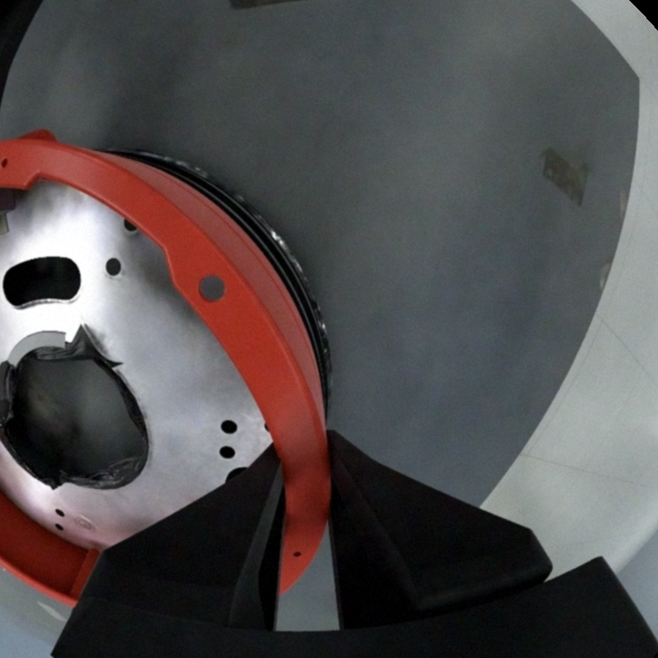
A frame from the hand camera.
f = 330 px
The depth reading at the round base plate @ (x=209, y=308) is 6.4 centimetres.
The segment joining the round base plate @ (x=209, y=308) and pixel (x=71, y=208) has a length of 8.0 centimetres.
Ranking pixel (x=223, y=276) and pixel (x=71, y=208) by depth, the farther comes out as pixel (x=71, y=208).
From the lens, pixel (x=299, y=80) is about 11.4 centimetres away.
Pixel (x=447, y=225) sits 14.4 centimetres from the camera.
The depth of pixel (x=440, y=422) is 17.8 centimetres.
